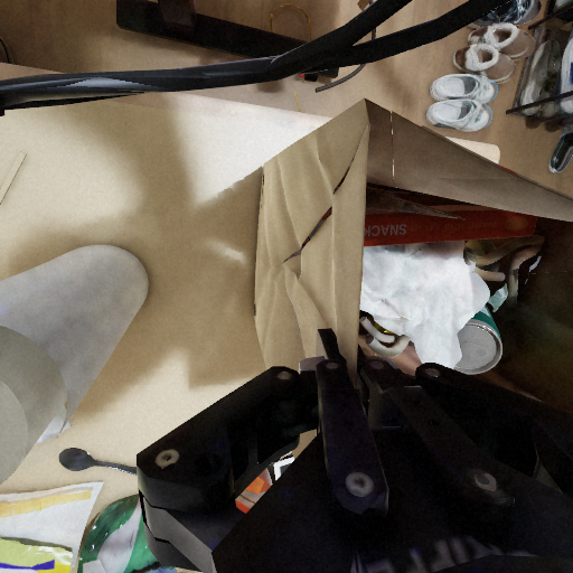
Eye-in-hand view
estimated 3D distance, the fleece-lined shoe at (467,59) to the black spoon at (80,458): 154.1 centimeters
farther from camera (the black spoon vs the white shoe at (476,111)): the white shoe
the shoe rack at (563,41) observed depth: 127.5 centimeters
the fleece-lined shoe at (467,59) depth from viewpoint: 115.2 centimeters
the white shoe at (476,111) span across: 11.1 centimeters
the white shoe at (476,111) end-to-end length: 26.0 centimeters
